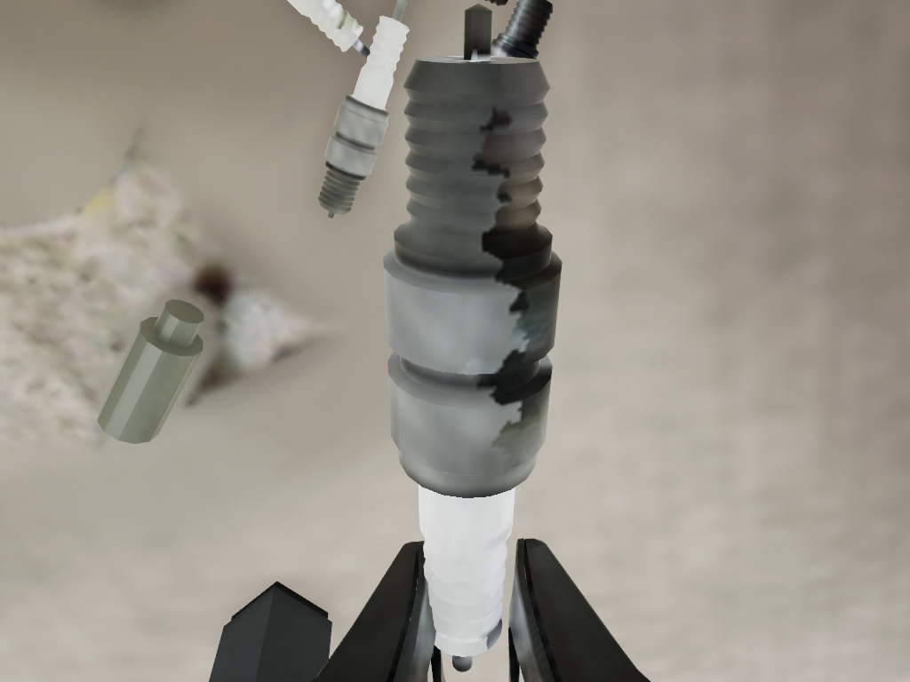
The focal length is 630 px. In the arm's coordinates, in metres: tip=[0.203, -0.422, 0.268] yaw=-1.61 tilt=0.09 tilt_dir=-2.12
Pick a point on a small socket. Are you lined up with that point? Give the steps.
Small socket: at (152, 364)
Spot straight below the gripper: (419, 222)
Gap right in the image ~ -0.109 m
Gap up in the image ~ -0.043 m
Image right, in the arm's axes = (cos(yaw), sin(yaw)) = (cos(-1.61), sin(-1.61)) = (-0.039, -0.999)
Image up, in the arm's axes = (-sin(yaw), cos(yaw)) = (0.999, -0.039)
Move = gap right * image right + gap up * image up = -0.109 * (-0.039, -0.999) + (-0.043) * (0.999, -0.039) = (-0.039, 0.111) m
Goal = tip + move = (0.203, -0.422) + (-0.039, 0.111) = (0.164, -0.311) m
Length of the move = sqrt((-0.039)**2 + 0.111**2) = 0.118 m
Lined up (within 0.02 m)? 0.118 >= 0.02, so no
